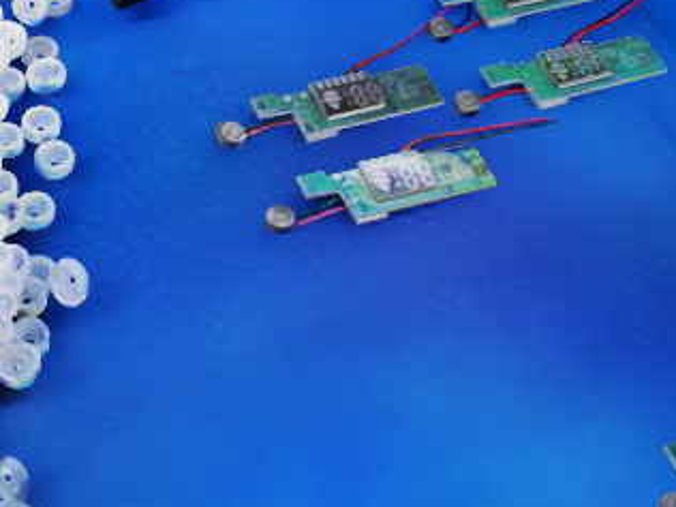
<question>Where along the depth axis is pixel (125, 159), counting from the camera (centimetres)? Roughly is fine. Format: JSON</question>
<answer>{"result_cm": 38}</answer>
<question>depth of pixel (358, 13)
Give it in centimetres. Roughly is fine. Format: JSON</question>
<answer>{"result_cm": 41}</answer>
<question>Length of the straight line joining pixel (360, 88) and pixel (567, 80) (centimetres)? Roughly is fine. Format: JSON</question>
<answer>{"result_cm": 5}</answer>
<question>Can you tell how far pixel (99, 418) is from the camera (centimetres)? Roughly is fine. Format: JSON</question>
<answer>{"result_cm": 34}</answer>
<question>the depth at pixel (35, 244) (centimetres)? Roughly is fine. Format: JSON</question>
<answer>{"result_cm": 36}</answer>
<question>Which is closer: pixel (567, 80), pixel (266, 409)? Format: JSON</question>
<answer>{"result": "pixel (266, 409)"}</answer>
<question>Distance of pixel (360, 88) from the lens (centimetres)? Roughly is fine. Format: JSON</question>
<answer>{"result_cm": 39}</answer>
